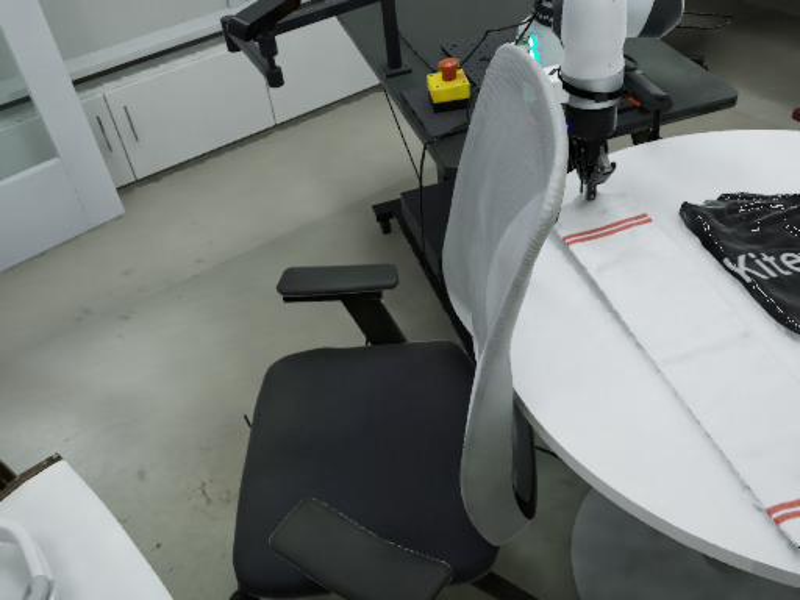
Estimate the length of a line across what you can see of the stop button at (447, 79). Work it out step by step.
Physical size: about 9.8 cm
Endpoints: (444, 59), (452, 110)
Apparent size = sqrt((452 - 444)^2 + (110 - 59)^2) = 52 px
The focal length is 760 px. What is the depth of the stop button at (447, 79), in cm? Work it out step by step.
Distance = focal length * physical size / apparent size = 760 * 9.8 / 52 = 143.2 cm
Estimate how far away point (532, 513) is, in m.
1.112
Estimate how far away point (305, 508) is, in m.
1.027
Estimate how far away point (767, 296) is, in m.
1.055
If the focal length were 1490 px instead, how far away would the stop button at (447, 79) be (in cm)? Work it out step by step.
Distance = focal length * physical size / apparent size = 1490 * 9.8 / 52 = 280.8 cm
